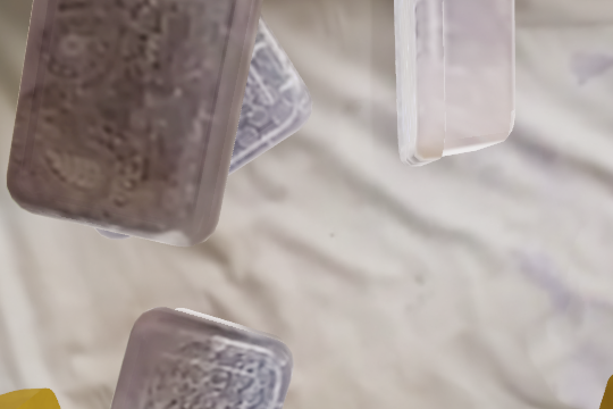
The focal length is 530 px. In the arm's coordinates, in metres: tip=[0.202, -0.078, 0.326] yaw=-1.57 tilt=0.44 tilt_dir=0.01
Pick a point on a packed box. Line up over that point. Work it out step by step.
Packed box: at (459, 93)
Where the gripper would land: (333, 255)
Offset right in the image: about 0.059 m
Offset up in the image: about 0.082 m
Image right, in the arm's axes = (cos(yaw), sin(yaw)) = (cos(-1.57), sin(-1.57)) = (0.001, -1.000)
Image up, in the arm's axes = (-sin(yaw), cos(yaw)) = (1.000, 0.001)
Move = offset right * image right + offset up * image up = 0.059 * (0.001, -1.000) + 0.082 * (1.000, 0.001) = (0.082, -0.059) m
Goal = tip + move = (0.202, -0.078) + (0.082, -0.059) = (0.284, -0.137) m
Distance to move = sqrt(0.082^2 + (-0.059)^2) = 0.101 m
Lined up to begin with (within 0.02 m)? 0.101 >= 0.02, so no
